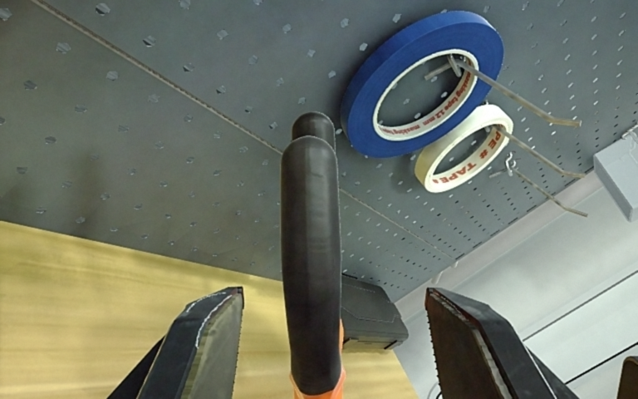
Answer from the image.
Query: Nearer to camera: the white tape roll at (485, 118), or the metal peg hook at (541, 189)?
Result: The white tape roll, it seems.
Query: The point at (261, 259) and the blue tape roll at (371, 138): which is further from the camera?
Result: Farther: the point at (261, 259)
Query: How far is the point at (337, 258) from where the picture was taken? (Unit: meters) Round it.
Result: 0.10 m from the camera.
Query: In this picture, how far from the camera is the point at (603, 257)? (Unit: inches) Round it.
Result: The point at (603, 257) sits about 30 in away.
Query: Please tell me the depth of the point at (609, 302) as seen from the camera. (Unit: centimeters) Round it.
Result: Looks like 77 cm.
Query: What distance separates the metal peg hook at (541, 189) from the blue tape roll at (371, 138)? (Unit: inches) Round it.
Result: The distance is about 9 in.
